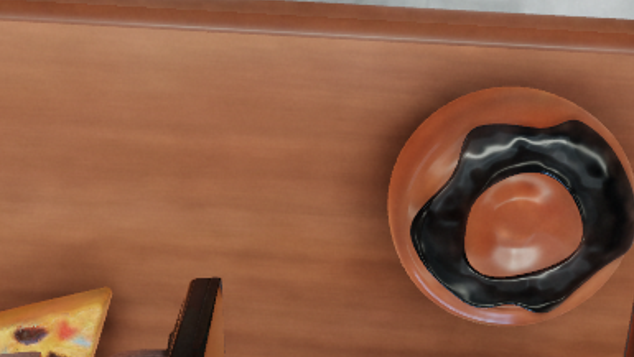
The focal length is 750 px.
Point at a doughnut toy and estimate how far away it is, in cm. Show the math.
Position in the image: (498, 250)
Opposite edges: (512, 87), (512, 325)
Size in the image = 325 - 87 = 238 px
Real size ≈ 5.9 cm
Distance = focal length · real size / size in the image = 750 · 5.9 / 238 = 18.6 cm
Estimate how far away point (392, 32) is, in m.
0.190
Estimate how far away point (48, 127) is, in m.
0.201
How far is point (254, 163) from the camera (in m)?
0.203
